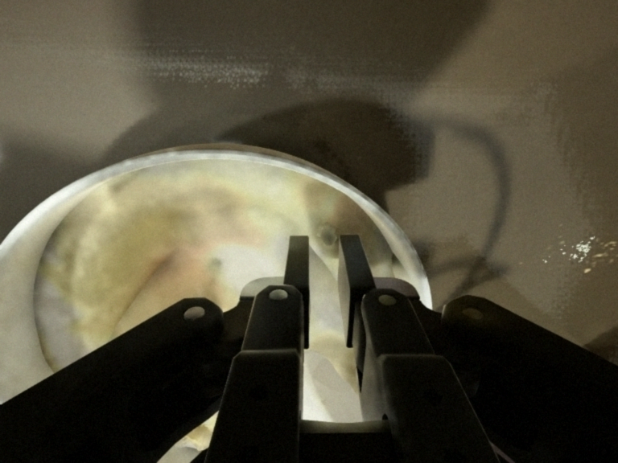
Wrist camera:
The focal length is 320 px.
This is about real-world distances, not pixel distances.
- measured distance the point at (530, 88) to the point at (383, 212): 133 mm
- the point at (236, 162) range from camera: 112 mm
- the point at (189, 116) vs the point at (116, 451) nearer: The point at (116, 451)
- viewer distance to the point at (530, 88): 171 mm
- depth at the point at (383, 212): 107 mm
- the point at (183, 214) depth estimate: 131 mm
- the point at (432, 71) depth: 159 mm
